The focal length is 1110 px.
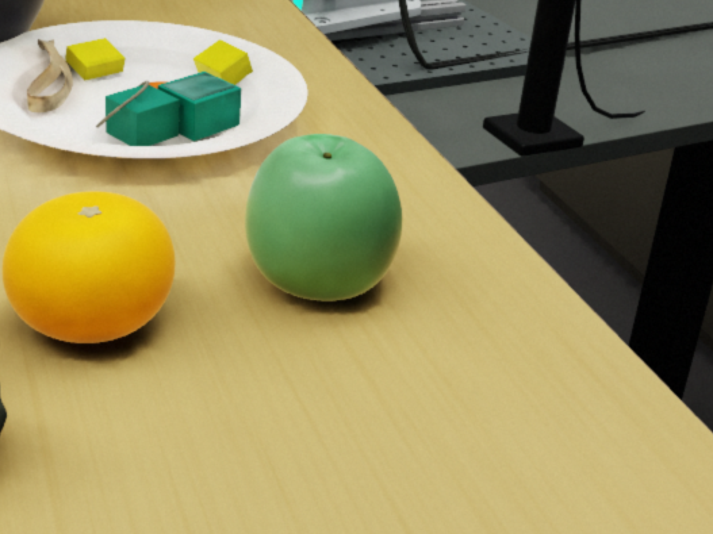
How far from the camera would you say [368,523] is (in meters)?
0.436

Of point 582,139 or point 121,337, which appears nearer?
point 121,337

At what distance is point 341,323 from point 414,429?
0.081m

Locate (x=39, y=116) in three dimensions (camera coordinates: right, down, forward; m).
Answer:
(-0.204, -0.097, 0.709)

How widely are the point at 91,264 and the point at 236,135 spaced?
22.2 centimetres

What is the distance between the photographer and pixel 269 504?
0.439m

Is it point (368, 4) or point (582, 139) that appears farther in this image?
point (368, 4)

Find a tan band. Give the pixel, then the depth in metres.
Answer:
(33, 89), 0.722 metres

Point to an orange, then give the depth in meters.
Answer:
(125,275), 0.485 meters

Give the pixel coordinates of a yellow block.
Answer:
(94, 58)

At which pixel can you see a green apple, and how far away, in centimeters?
(311,202), 52.2 centimeters

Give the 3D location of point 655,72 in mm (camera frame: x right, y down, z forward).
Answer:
(323, -210, 1187)

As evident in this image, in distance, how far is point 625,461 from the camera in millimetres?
480

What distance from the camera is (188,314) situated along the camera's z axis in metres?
0.541

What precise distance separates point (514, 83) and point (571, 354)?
0.632 metres

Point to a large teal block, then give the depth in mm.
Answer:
(210, 93), 695 mm

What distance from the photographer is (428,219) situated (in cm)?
64.3

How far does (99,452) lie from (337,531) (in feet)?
0.337

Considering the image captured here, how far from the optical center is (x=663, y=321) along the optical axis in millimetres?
1721

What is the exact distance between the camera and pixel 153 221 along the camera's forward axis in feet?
1.668

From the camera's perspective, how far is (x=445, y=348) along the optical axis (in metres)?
0.538

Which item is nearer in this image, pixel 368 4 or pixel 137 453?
pixel 137 453
